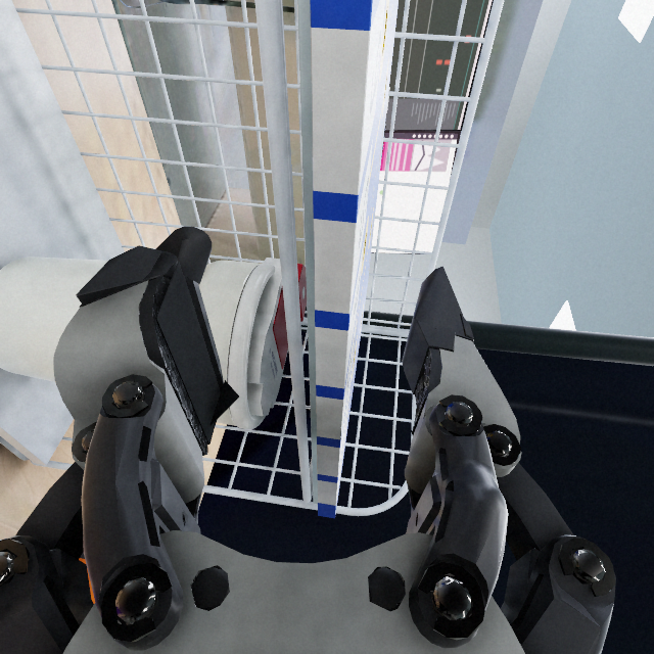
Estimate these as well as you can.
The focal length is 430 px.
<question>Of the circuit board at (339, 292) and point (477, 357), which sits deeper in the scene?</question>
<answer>Point (477, 357).</answer>
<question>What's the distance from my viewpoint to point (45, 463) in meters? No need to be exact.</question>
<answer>Around 0.28 meters.</answer>
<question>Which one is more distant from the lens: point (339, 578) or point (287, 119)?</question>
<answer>Point (287, 119).</answer>
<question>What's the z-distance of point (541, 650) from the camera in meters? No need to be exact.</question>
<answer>Around 0.07 meters.</answer>
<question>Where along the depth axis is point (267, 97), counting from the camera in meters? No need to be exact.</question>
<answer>Around 0.09 meters.</answer>
